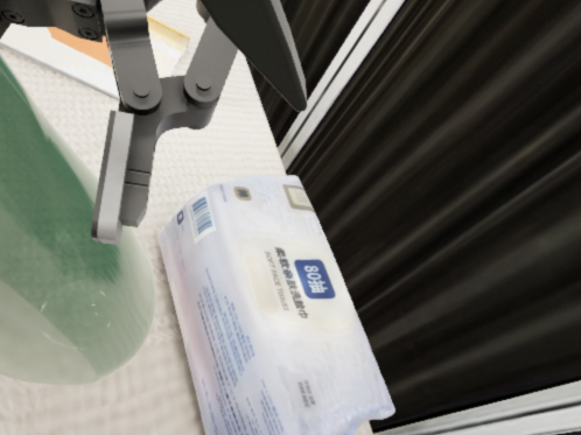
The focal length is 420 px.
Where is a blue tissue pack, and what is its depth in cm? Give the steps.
Location: (235, 239)
Opposite edges: (191, 371), (363, 330)
Apparent size = sqrt((363 - 191)^2 + (371 - 330)^2) = 177 px
True size: about 12.9 cm
Distance = focal length * true size / apparent size = 420 * 12.9 / 177 = 30.6 cm
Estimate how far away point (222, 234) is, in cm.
29.5
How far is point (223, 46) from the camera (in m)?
0.133
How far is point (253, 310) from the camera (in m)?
0.269
